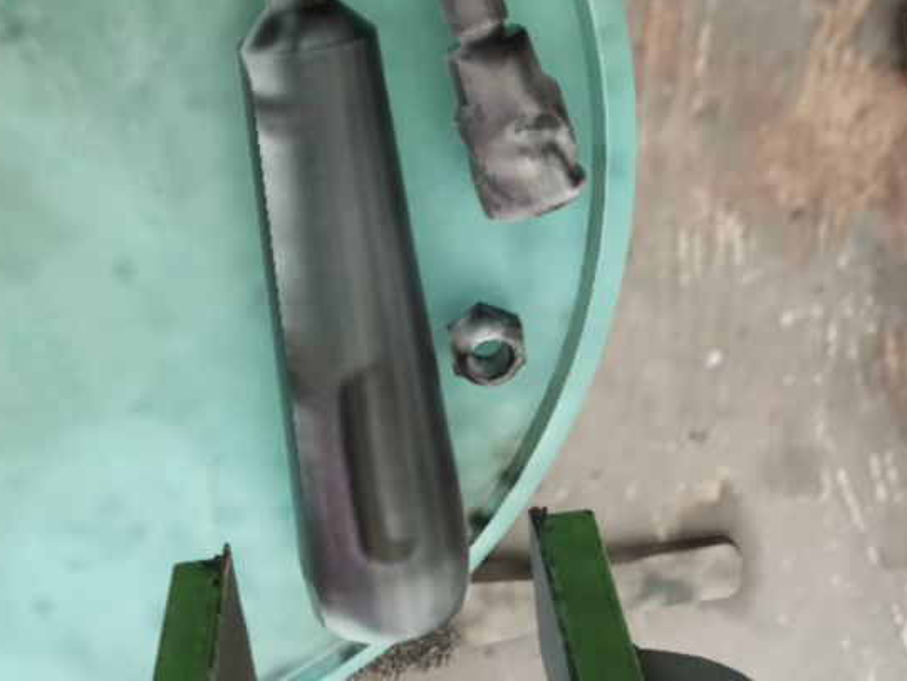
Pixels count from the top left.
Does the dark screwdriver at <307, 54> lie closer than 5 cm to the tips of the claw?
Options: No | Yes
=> No
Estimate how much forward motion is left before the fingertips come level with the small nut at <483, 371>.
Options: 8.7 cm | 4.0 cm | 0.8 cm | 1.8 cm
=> 1.8 cm
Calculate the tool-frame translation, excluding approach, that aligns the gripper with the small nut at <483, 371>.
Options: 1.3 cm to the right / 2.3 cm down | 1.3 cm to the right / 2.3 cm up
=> 1.3 cm to the right / 2.3 cm up
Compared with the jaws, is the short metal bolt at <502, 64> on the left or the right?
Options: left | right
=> right
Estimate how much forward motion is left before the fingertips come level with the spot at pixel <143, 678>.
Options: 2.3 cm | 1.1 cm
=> 2.3 cm
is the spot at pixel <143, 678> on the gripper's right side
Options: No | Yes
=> No
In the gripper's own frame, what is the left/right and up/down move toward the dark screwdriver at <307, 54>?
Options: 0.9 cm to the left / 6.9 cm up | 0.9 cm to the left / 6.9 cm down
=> 0.9 cm to the left / 6.9 cm up
